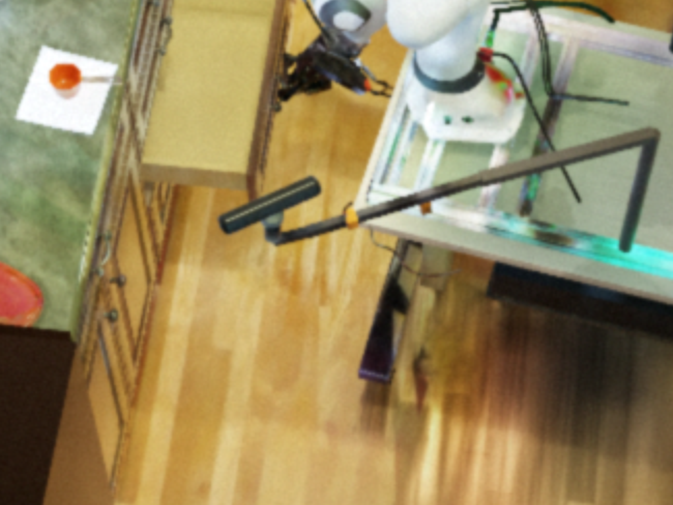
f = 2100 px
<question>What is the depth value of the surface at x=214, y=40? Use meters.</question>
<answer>4.51</answer>
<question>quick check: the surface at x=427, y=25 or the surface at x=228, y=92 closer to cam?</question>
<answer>surface at x=427, y=25</answer>
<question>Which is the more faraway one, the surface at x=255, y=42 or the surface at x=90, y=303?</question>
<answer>surface at x=255, y=42</answer>
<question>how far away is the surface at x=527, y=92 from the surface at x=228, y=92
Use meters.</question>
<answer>0.80</answer>
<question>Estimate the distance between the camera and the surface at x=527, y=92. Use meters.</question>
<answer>3.90</answer>
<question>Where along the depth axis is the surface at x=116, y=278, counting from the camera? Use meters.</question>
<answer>4.01</answer>
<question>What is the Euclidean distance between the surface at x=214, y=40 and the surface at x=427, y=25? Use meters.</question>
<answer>0.97</answer>
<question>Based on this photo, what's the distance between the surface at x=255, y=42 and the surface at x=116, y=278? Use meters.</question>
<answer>0.75</answer>
